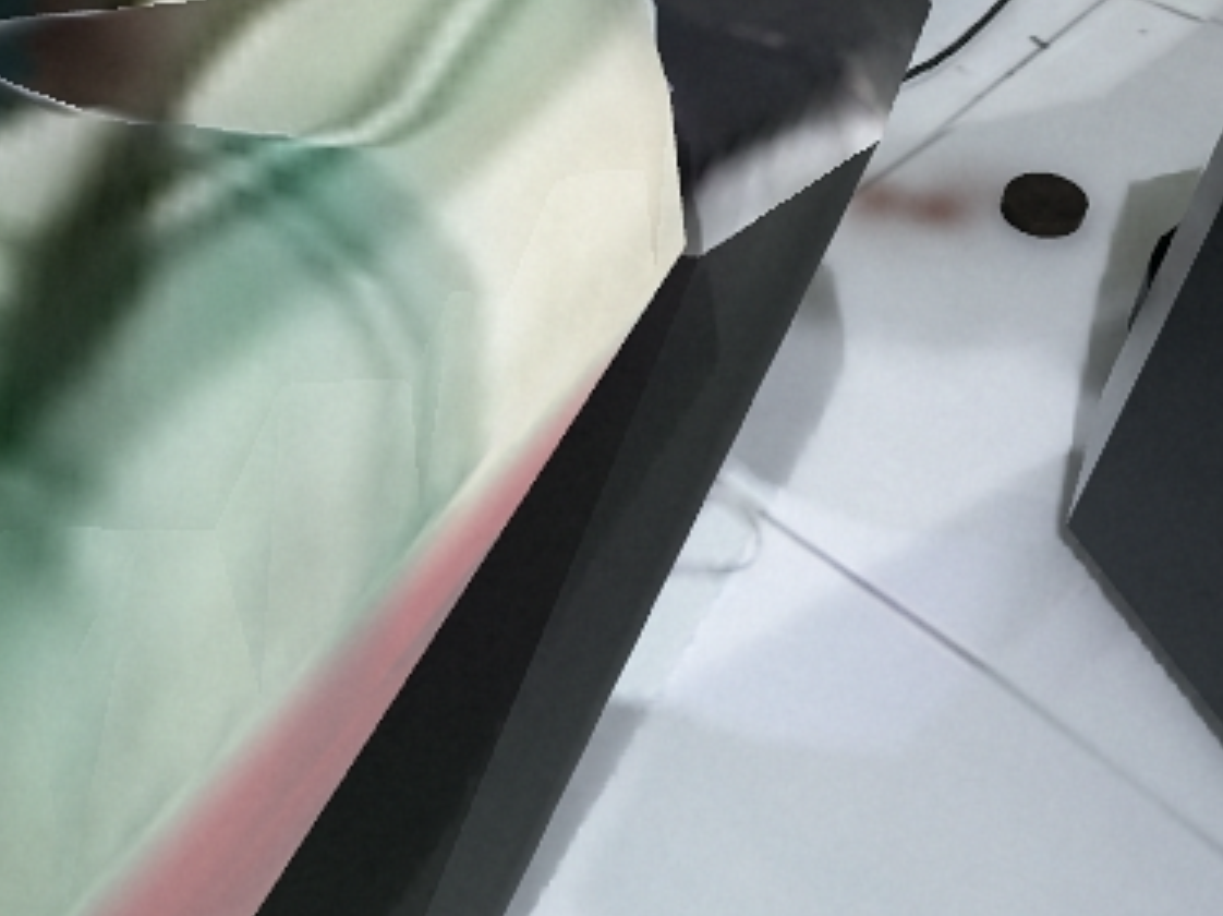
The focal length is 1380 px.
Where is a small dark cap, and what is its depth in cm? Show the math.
Position in the image: (1048, 214)
Endpoints: (1001, 206), (1088, 206)
Apparent size = 1088 - 1001 = 87 px
Actual size ~ 4.5 cm
Distance from the camera = focal length * actual size / apparent size = 1380 * 4.5 / 87 = 71.4 cm
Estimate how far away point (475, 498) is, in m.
0.143
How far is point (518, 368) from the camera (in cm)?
13.4
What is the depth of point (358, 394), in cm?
11.7
